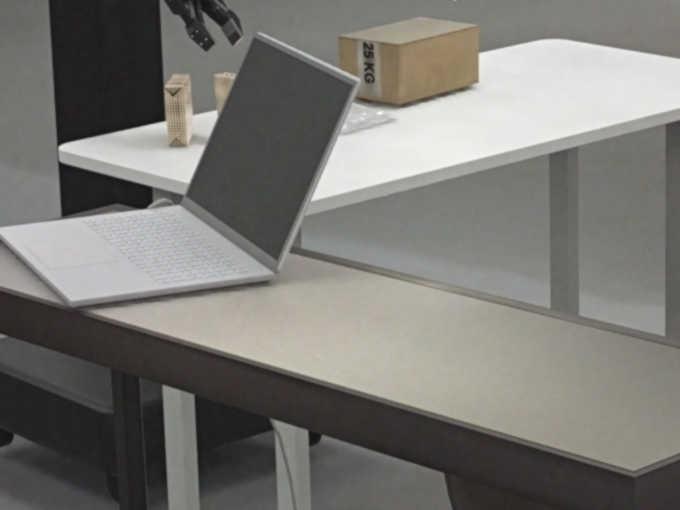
### How much further from the lens than the laptop at <230, 219> is the beige plaid box at <178, 111>? Measure in centimetres. Answer in JSON.
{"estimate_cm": 114}

### What depth does the camera see the brown cardboard box at <412, 56> at? Measure in centimetres. Answer in JSON.
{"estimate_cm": 458}

### Camera-to-point <153, 51> range? Measure in centimetres. Answer in JSON.
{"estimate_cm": 512}

### Tell me the distance from the viewpoint to point <42, 409>. Measure in centimetres. Answer in JSON.
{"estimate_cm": 504}

### How far is point <435, 499> from me, looking through this camera? Measure in centimetres. Answer in JSON.
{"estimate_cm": 500}

### Looking at this photo, what's the depth of point <264, 209>? Measure in centimetres. Answer in JSON.
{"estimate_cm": 312}

### Find the depth of point <450, 114>. Measure in centimetres. Answer in JSON.
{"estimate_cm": 453}

### What's the distance to point <455, 55> from the camera position? Measure in centimetres. Answer in JSON.
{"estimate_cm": 467}

